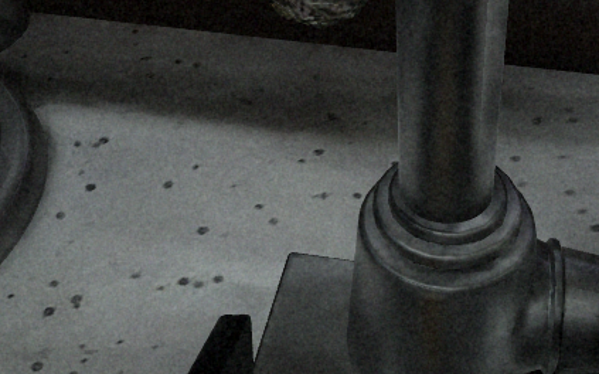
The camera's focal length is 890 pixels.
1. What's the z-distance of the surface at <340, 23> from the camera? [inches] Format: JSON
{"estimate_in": 12.7}
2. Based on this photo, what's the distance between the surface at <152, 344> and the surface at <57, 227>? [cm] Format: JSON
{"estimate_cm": 5.5}
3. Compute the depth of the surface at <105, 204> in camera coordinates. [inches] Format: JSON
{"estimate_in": 11.3}
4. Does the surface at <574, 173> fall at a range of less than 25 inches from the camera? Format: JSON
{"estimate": true}
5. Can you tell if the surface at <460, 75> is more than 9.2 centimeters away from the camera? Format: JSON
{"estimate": true}
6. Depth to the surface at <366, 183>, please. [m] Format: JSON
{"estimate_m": 0.284}
